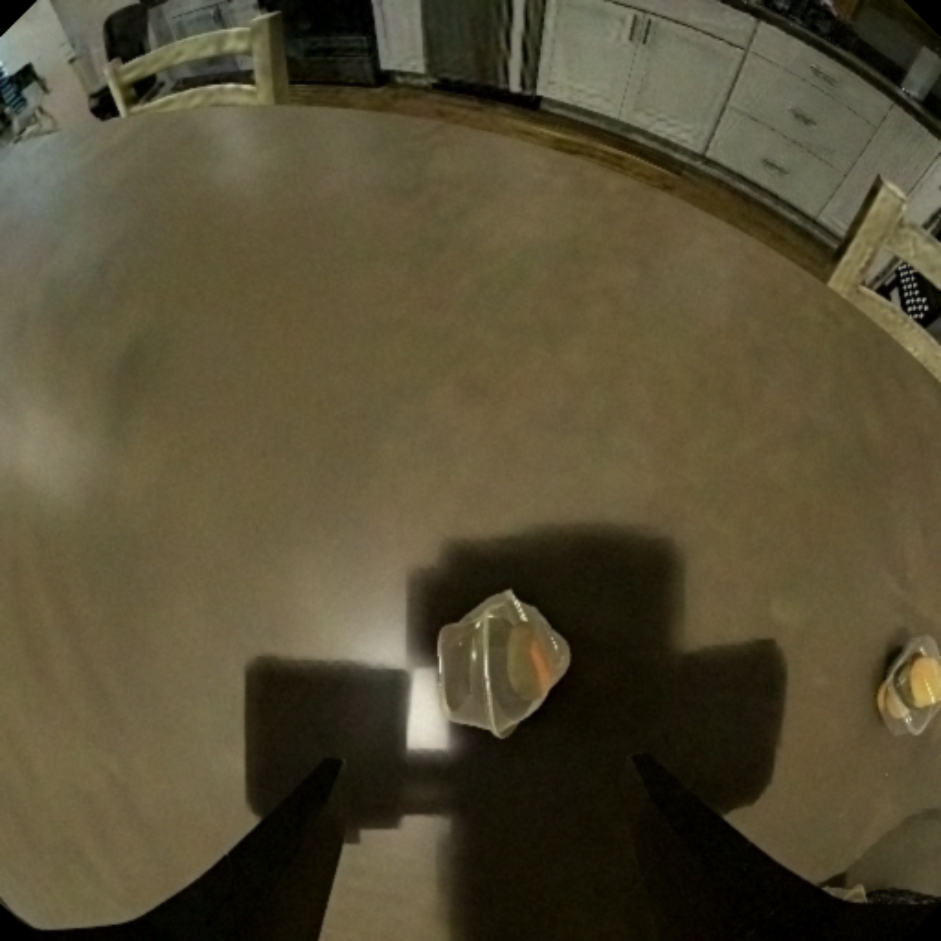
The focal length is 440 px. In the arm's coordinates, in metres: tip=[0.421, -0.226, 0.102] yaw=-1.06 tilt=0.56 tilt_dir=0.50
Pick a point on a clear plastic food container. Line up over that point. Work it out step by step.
Clear plastic food container: pixel (476, 669)
Going straight down, the gripper lands at: (480, 721)
Error right in the picture ≈ -0.002 m
Error up in the picture ≈ 0.024 m
Picture right, in the arm's axes = (cos(yaw), sin(yaw)) = (cos(-1.06), sin(-1.06)) = (0.489, -0.872)
Picture up, in the arm's axes = (-sin(yaw), cos(yaw)) = (0.872, 0.489)
Move = error right * picture right + error up * picture up = -0.002 * (0.489, -0.872) + 0.024 * (0.872, 0.489) = (0.020, 0.013) m
New position = tip + move = (0.421, -0.226) + (0.020, 0.013) = (0.441, -0.213) m
Length of the move = sqrt(0.020^2 + 0.013^2) = 0.024 m
Already lined up (within 0.02 m)? 0.024 >= 0.02, so no
